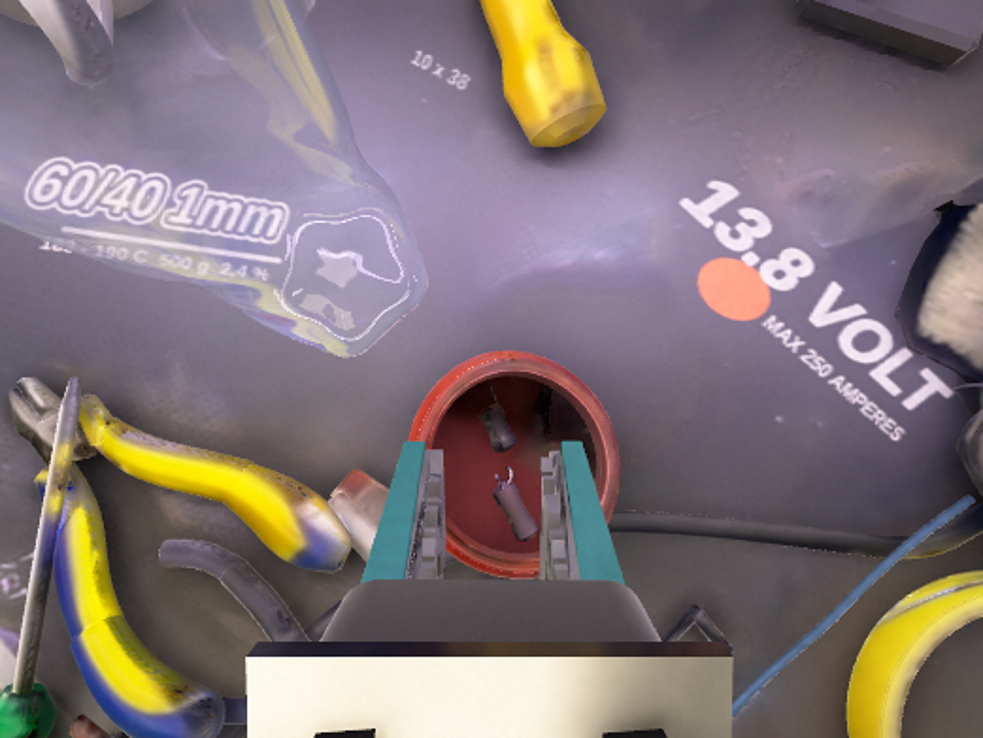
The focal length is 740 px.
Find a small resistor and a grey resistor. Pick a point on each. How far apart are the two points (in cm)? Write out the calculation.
Small resistor: at (516, 514), depth: about 20.5 cm
Grey resistor: at (500, 429), depth: about 20.7 cm
Difference across the image: about 2.4 cm
Depth difference = 20.7 - 20.5 = 0.2 cm
Total distance = sqrt(difference across the image^2 + depth difference^2) = sqrt(2.4^2 + 0.2^2) = 2.4 cm
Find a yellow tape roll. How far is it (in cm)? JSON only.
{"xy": [951, 597], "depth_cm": 21.4}
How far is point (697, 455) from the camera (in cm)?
23.2
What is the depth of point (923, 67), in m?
0.238
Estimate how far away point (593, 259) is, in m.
0.236
